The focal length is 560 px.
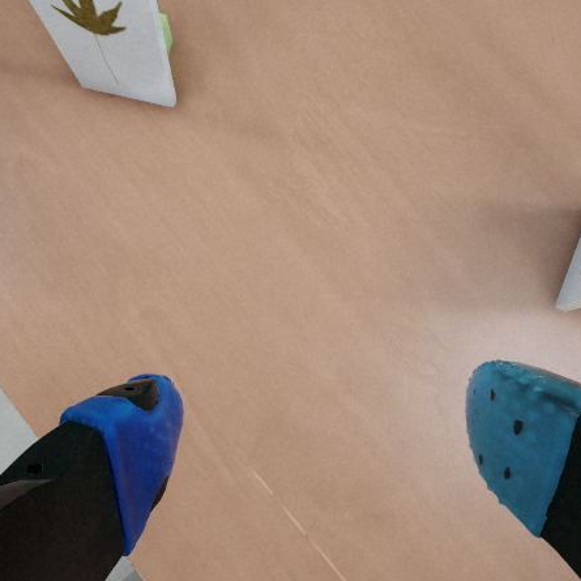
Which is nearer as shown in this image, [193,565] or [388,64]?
[193,565]

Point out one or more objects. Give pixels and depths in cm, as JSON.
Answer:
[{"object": "white leaf card", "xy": [107, 21], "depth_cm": 23.6}]

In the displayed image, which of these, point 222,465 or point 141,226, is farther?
point 141,226

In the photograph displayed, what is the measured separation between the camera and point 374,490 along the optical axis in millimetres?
256

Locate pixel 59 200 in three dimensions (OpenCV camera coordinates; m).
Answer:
(-0.115, -0.045, 0.275)

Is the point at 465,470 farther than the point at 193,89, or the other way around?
the point at 193,89

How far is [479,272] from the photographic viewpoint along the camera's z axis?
0.28m

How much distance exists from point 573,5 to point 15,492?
353 millimetres

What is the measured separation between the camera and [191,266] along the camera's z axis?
272mm

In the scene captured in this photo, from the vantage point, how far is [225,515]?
0.819 feet

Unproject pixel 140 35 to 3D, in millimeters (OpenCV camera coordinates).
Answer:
(-64, -108, 240)

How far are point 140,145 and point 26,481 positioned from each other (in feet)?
0.77

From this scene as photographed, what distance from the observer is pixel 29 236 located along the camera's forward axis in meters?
0.27

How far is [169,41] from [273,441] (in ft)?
0.68

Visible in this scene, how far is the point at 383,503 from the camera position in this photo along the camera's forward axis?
25.5cm

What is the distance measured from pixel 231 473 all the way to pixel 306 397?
0.160ft

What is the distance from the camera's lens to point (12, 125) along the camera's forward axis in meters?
0.28

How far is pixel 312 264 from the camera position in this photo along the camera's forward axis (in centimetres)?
27.5
